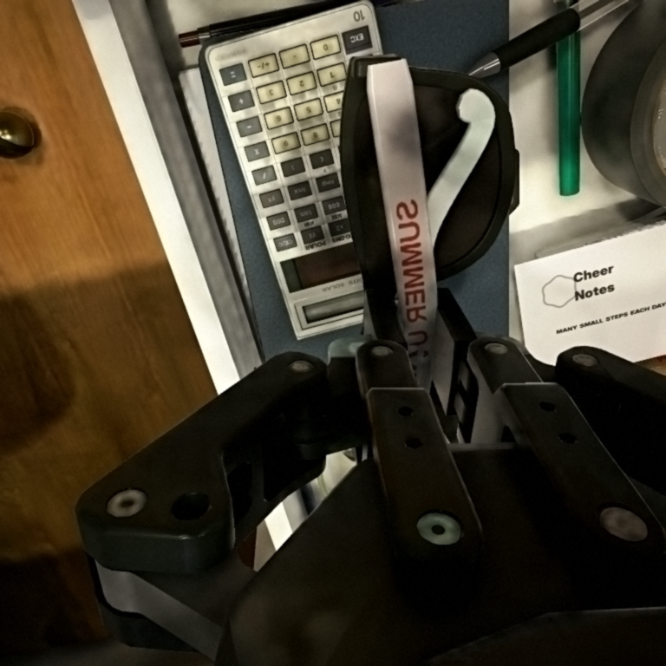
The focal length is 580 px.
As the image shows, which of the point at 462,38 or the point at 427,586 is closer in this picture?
the point at 427,586

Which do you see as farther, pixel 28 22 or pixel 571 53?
pixel 28 22

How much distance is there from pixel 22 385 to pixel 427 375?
2.984ft

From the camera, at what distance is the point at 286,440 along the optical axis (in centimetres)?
12.7

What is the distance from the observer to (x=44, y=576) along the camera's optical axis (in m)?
1.108

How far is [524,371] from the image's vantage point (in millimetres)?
120

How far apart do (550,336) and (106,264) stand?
27.18 inches

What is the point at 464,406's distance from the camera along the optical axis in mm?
137

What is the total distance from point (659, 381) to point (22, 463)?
1.070m

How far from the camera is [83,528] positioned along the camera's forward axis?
0.085m

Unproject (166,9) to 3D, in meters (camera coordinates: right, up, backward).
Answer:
(-0.074, 0.144, -0.257)

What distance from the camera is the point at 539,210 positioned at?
1.012ft

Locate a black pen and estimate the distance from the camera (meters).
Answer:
[492, 65], 0.239 meters

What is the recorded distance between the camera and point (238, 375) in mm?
276

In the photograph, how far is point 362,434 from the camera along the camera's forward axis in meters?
0.131

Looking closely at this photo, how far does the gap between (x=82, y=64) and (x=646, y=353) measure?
2.321 feet

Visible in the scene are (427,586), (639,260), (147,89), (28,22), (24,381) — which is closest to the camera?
(427,586)

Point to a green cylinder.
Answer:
(569, 101)

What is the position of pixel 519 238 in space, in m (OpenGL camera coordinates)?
(0.102, 0.051, -0.315)
